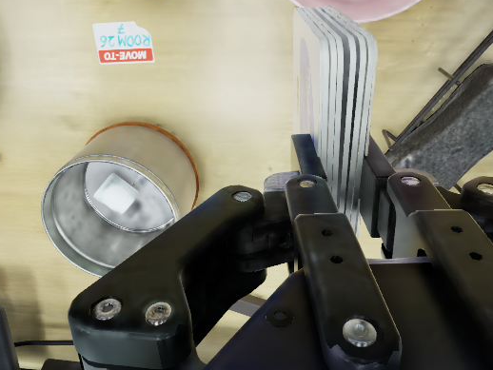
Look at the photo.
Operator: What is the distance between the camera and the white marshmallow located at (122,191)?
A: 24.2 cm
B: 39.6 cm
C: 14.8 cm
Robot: B
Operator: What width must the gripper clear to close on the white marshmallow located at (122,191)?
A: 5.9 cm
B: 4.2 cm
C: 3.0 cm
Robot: C
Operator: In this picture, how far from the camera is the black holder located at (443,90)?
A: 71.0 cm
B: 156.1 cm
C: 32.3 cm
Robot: C
